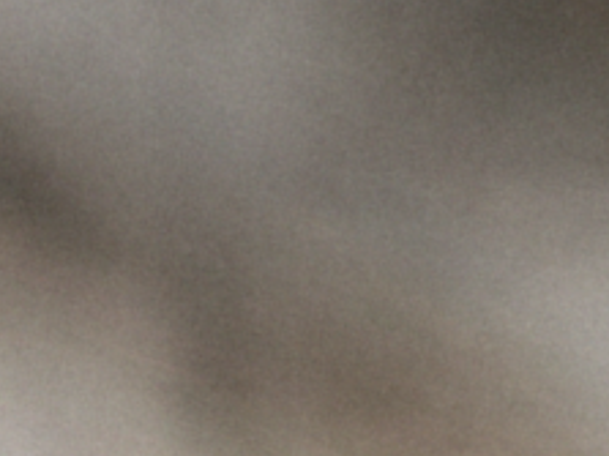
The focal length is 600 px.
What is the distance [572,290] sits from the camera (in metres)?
0.113

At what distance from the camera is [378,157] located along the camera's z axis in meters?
0.096

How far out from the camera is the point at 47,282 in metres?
0.095

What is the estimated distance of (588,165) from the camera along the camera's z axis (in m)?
0.102

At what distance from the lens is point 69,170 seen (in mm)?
88

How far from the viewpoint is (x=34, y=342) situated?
0.099 m

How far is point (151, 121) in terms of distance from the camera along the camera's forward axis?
3.43 inches

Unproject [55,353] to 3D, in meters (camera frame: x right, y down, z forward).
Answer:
(-0.047, 0.023, 0.101)

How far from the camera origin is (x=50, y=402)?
0.106 metres

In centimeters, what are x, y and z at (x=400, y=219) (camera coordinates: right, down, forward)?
(1.3, 0.0, 10.1)

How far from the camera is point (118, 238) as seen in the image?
9.4 cm
